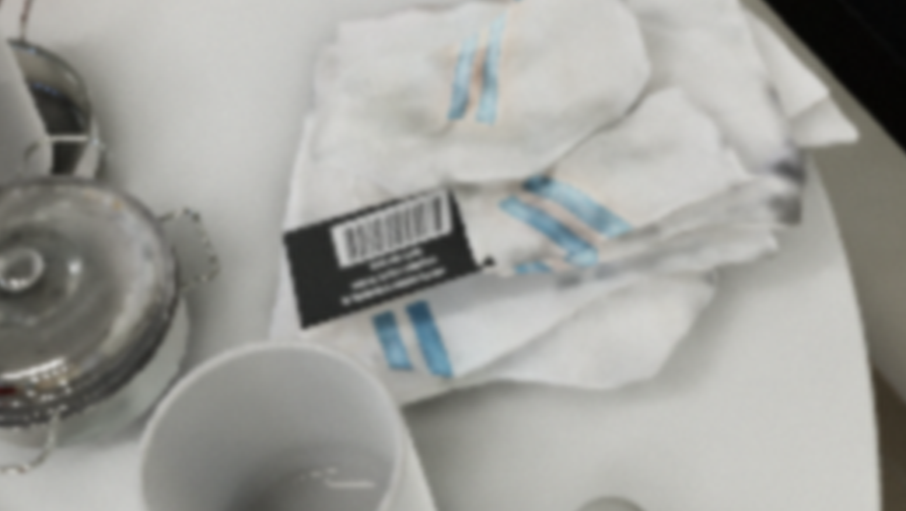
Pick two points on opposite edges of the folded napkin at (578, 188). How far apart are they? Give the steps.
True size ≈ 10.0 cm
Endpoints: (465, 234), (719, 131)
Apparent size = sqrt((719 - 465)^2 + (234 - 131)^2) = 274 px
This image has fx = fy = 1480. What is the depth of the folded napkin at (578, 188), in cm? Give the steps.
Depth = focal length * true size / apparent size = 1480 * 10.0 / 274 = 54.0 cm
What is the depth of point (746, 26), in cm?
60.0
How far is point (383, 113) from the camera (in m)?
0.56
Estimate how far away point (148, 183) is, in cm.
60.8
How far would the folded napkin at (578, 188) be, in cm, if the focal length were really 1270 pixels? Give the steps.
Depth = focal length * true size / apparent size = 1270 * 10.0 / 274 = 46.4 cm
